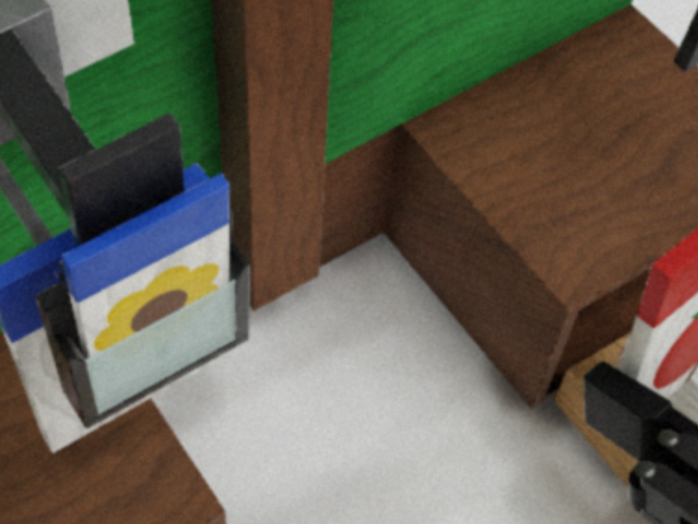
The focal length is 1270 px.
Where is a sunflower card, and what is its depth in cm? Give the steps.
Position in the image: (110, 293)
Edge pixels: (72, 307), (229, 227)
Span in pixels = √((229 − 72)² + (307 − 227)²) = 176 px
Physical span ≈ 3.1 cm
Depth = focal length × physical span ÷ span in pixels = 1270 × 3.1 ÷ 176 = 22.4 cm
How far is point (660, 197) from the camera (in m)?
0.391
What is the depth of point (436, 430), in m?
0.427
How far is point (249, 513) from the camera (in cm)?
41.5
